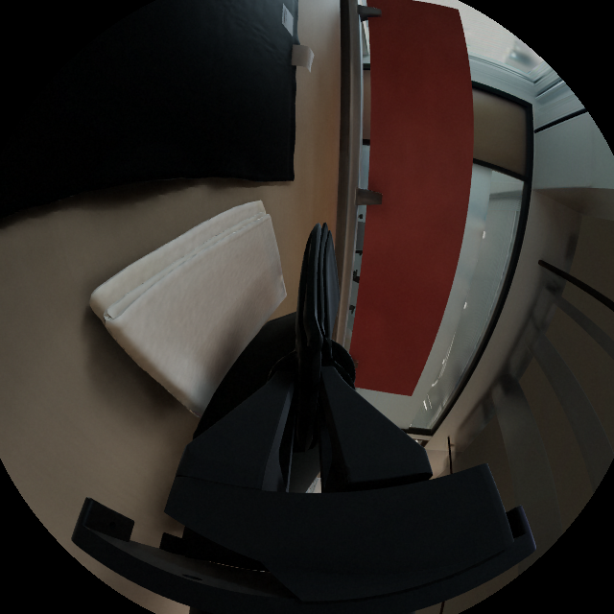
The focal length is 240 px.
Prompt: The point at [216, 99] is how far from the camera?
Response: 10.9 centimetres.

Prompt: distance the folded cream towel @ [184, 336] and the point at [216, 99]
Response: 16.1 centimetres.

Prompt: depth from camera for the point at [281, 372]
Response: 8.5 centimetres.

